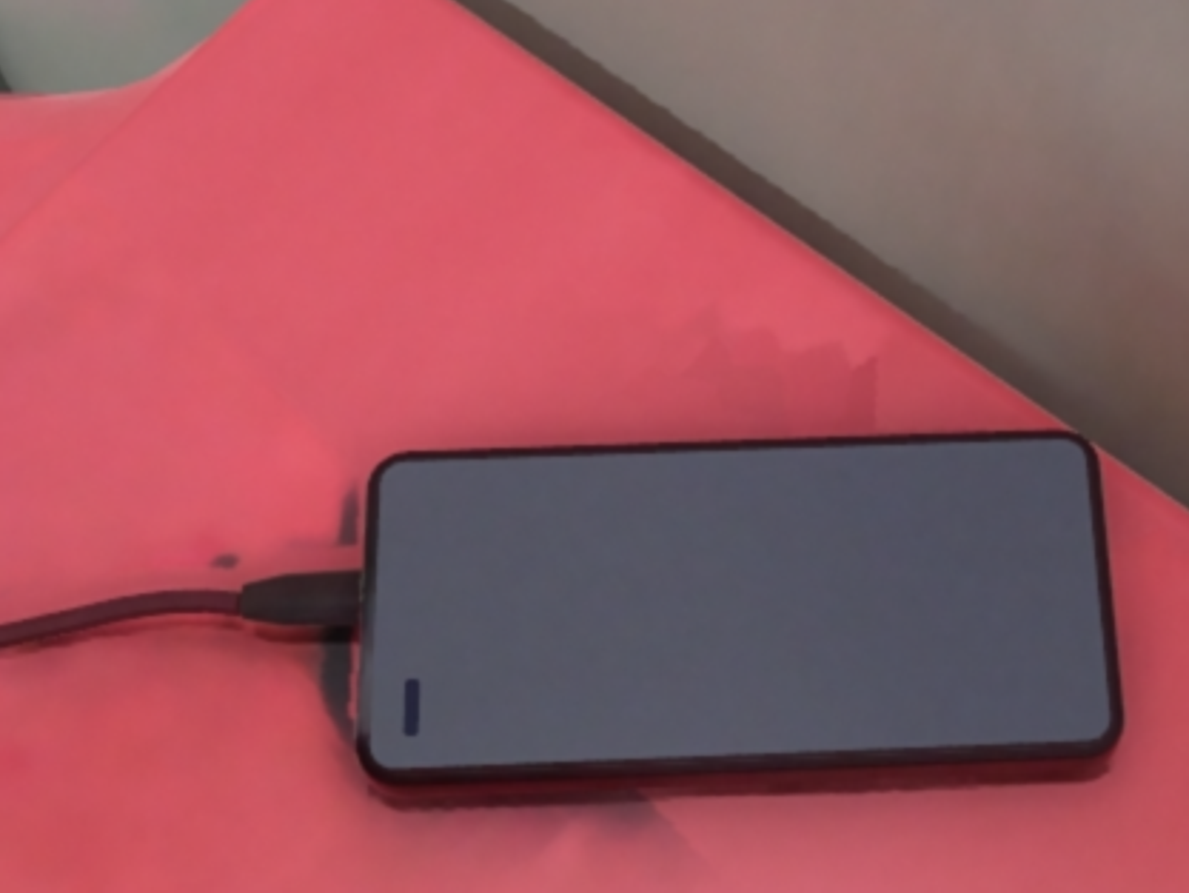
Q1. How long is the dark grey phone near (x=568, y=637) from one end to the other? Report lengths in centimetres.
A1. 15.5 centimetres

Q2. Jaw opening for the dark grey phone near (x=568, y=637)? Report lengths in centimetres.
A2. 7.5 centimetres

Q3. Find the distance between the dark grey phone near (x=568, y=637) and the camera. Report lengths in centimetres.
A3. 47.5 centimetres

